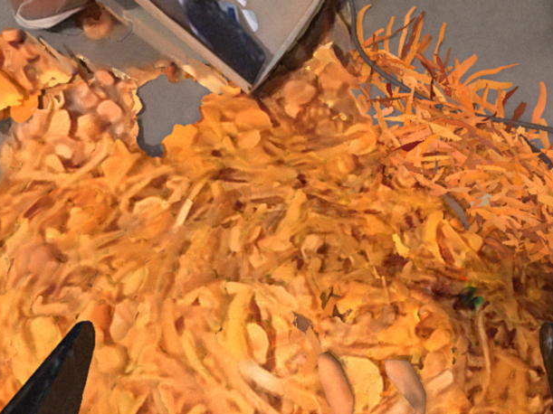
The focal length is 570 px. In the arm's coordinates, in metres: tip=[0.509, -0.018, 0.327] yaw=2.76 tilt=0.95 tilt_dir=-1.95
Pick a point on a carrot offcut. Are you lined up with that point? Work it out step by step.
Carrot offcut: at (342, 390)
Spot straight below the gripper: (311, 339)
Error right in the image ≈ 0.025 m
Error up in the image ≈ -0.040 m
Image right, in the arm's axes = (cos(yaw), sin(yaw)) = (cos(2.76), sin(2.76)) = (-0.928, 0.372)
Image up, in the arm's axes = (-sin(yaw), cos(yaw)) = (-0.372, -0.928)
Move = error right × image right + error up × image up = 0.025 × (-0.928, 0.372) + (-0.040) × (-0.372, -0.928) = (-0.008, 0.046) m
Goal = tip + move = (0.509, -0.018) + (-0.008, 0.046) = (0.501, 0.028) m
Length of the move = √((-0.008)² + 0.046²) = 0.047 m
Lined up (within 0.02 m)? 0.047 ≥ 0.02, so no
